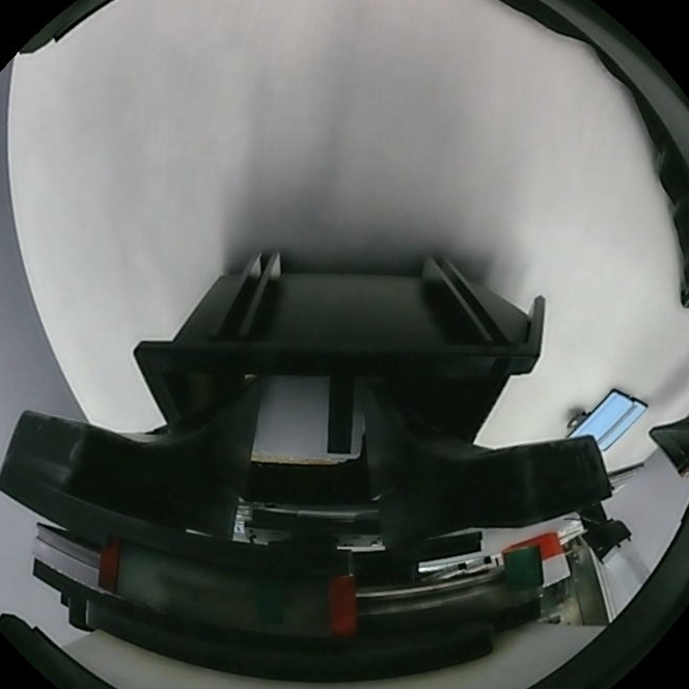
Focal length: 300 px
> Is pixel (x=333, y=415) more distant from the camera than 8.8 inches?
No
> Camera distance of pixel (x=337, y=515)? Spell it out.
Fourteen inches
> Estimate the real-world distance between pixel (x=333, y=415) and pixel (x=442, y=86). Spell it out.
Seven inches
